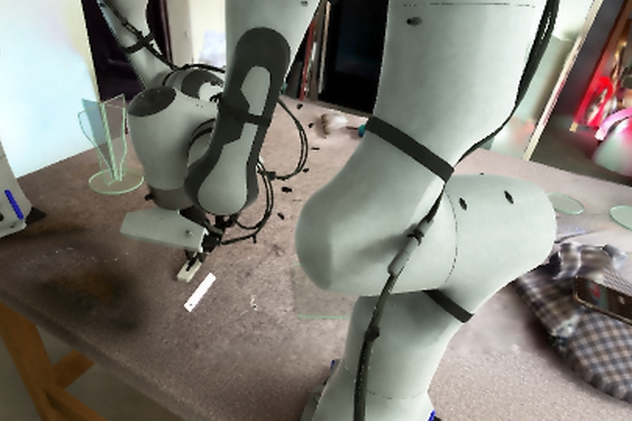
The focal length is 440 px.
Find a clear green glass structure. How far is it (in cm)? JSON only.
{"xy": [114, 176], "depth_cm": 112.3}
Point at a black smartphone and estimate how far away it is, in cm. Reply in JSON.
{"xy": [629, 304], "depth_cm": 77.9}
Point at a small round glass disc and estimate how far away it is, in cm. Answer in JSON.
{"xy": [560, 206], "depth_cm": 117.4}
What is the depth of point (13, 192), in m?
0.931
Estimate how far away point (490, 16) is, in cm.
30.7
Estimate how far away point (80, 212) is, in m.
1.014
